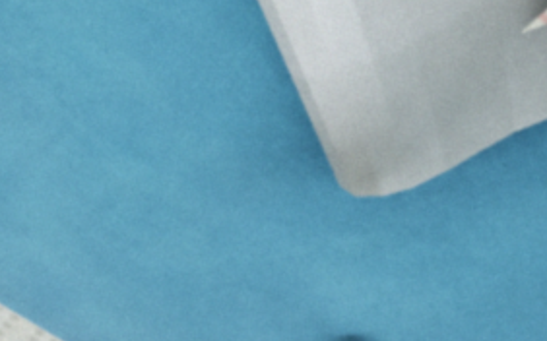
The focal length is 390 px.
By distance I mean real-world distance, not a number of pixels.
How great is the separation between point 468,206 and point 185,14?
0.489 feet

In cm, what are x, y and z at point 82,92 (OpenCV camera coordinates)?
(-8.5, -3.8, 20.0)

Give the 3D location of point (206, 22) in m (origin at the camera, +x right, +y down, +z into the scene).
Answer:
(-0.023, -0.059, 0.157)

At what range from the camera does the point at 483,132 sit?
0.127m

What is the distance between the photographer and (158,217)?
0.243 m

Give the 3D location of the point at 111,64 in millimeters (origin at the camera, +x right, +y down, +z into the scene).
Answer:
(-67, -47, 185)

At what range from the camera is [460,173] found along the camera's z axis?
161 mm

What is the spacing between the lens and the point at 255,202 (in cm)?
21.2

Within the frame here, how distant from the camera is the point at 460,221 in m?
0.178

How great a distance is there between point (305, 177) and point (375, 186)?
5.9 centimetres

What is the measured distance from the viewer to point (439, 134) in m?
0.123

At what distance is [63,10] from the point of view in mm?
176

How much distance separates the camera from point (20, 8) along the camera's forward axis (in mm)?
182

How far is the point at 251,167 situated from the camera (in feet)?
0.647
